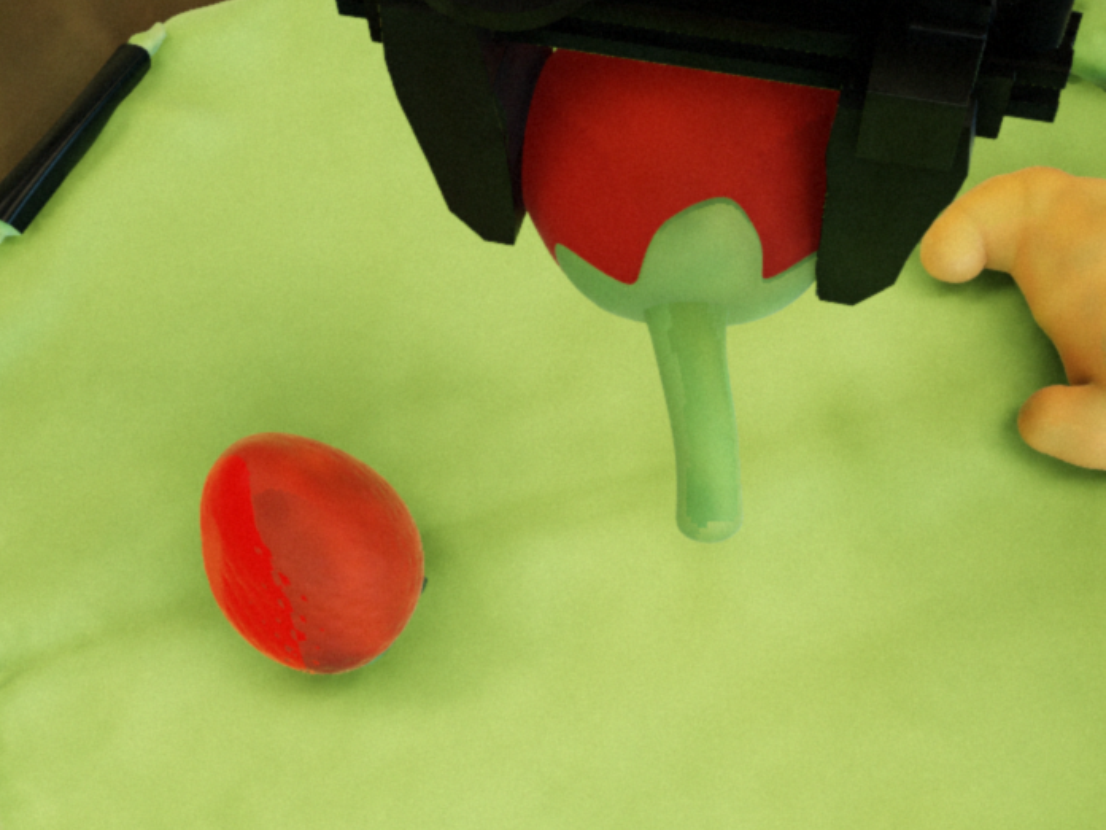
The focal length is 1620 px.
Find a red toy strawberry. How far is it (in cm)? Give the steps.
Position in the image: (342, 547)
Opposite edges: (200, 501), (414, 608)
Apparent size = √((414 - 200)² + (608 - 501)²) = 239 px
Actual size ≈ 4.1 cm
Distance from the camera = focal length · actual size / apparent size = 1620 · 4.1 / 239 = 27.8 cm
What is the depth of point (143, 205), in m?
0.349
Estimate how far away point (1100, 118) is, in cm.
34.0
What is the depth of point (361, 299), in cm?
33.3
